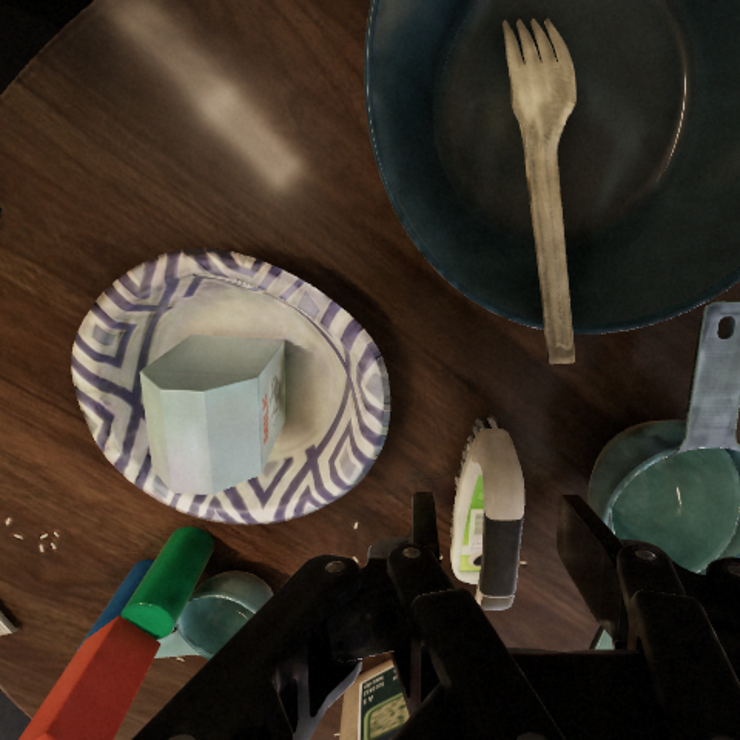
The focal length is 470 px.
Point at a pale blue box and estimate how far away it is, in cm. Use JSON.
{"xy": [227, 413], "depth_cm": 20.2}
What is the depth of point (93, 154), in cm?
22.3
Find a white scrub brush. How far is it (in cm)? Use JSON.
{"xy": [492, 500], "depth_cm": 23.1}
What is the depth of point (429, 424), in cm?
28.4
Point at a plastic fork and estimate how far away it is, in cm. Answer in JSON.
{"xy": [544, 102], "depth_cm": 18.7}
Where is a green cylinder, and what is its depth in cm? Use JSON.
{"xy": [164, 598], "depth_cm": 25.8}
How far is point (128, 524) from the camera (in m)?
0.31
